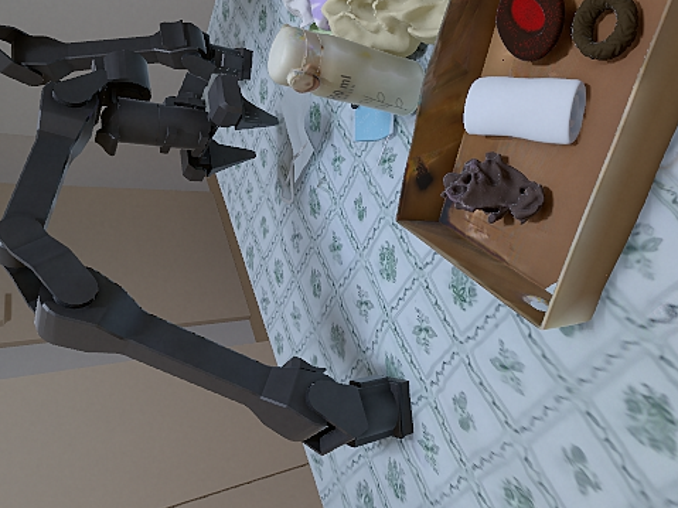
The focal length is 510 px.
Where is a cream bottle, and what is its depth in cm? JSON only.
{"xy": [357, 78], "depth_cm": 55.0}
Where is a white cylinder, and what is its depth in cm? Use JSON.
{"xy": [535, 116], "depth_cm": 44.5}
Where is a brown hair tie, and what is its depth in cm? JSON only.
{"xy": [582, 17], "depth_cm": 41.7}
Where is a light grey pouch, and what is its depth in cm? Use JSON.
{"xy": [296, 105], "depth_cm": 83.8}
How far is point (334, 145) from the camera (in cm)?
77.2
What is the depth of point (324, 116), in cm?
79.5
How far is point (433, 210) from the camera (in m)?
0.566
